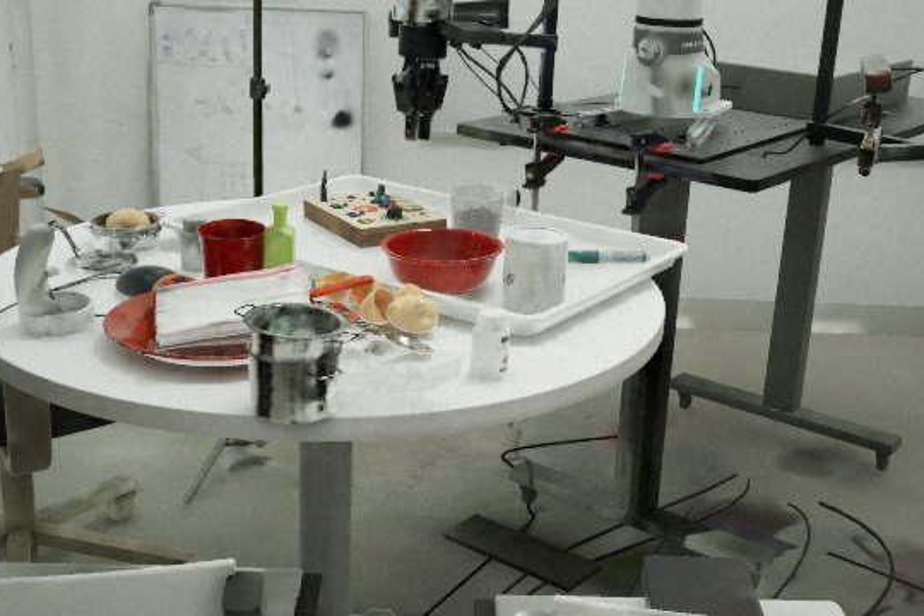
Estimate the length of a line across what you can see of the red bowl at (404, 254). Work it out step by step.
True size ≈ 14.0 cm
Opposite edges: (388, 261), (495, 261)
Size in pixels = 495 − 388 = 107 px
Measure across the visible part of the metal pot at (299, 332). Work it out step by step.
True size ≈ 10.3 cm
Opposite edges: (249, 332), (354, 332)
Size in pixels = 354 − 249 = 105 px
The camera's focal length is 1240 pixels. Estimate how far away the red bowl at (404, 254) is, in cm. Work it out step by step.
Depth = focal length × true size / size in pixels = 1240 × 14.0 / 107 = 162.2 cm
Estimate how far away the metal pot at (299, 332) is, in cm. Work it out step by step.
Depth = focal length × true size / size in pixels = 1240 × 10.3 / 105 = 121.6 cm
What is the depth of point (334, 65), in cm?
343.1
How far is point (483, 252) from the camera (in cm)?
170.4
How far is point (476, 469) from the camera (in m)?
2.796
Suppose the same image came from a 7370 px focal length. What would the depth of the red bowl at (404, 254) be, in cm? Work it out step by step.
Depth = focal length × true size / size in pixels = 7370 × 14.0 / 107 = 964.3 cm
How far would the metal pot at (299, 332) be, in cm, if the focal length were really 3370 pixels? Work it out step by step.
Depth = focal length × true size / size in pixels = 3370 × 10.3 / 105 = 330.6 cm
